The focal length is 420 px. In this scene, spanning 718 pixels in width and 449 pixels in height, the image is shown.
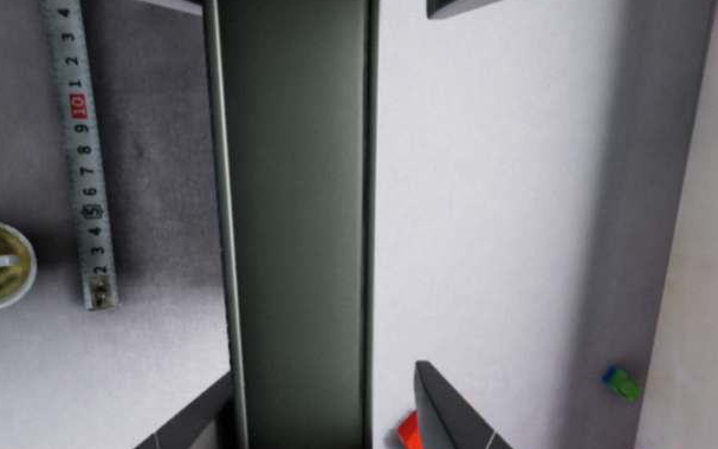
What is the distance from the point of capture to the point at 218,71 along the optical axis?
7.8 cm

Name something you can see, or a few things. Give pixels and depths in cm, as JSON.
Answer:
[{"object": "tape measure", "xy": [81, 103], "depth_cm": 19.7}]

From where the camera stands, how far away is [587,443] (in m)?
0.39

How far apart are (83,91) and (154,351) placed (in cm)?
14.0

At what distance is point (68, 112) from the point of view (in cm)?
19.6

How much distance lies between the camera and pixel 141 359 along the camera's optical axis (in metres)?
0.24

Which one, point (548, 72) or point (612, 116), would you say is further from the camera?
point (612, 116)

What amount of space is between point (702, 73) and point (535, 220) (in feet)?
0.61

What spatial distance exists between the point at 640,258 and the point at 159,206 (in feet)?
1.21

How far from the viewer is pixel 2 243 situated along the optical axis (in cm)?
18.9

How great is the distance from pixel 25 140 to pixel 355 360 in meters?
0.20

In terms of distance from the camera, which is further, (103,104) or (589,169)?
(589,169)

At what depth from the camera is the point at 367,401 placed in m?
0.10

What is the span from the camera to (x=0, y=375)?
21.4 cm

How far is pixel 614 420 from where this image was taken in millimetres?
391

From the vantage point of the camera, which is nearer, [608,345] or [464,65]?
[464,65]

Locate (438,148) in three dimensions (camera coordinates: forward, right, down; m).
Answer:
(0.269, 0.051, -0.049)

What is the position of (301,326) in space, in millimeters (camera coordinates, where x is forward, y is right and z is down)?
(89, -12, 22)
